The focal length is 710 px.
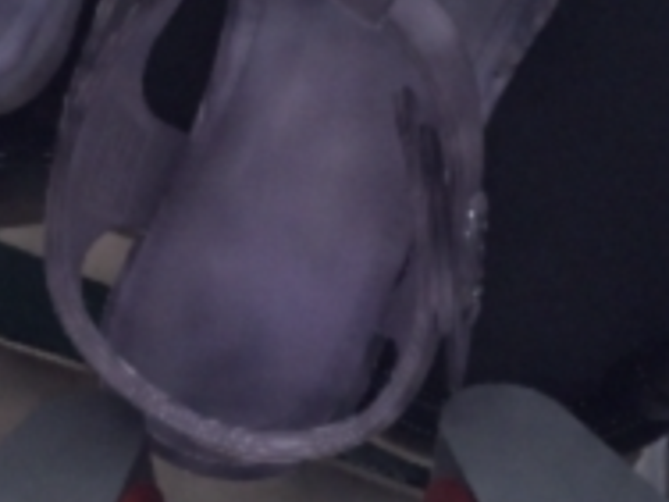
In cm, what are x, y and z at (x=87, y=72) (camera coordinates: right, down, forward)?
(-3.6, -2.5, 10.2)

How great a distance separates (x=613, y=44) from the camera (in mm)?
165

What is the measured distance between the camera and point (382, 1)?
9.0 centimetres

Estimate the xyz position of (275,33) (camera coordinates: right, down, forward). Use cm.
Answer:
(-1.3, -4.1, 14.5)

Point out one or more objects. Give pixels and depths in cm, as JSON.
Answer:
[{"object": "purple sandal", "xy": [332, 55], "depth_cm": 14.2}]

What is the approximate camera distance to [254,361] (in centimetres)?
12.7

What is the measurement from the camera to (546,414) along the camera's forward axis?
0.102 m

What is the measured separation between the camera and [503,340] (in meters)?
0.157

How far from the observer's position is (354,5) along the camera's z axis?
0.091 metres

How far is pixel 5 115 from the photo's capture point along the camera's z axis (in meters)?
0.167

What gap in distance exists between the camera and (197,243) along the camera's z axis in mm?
133
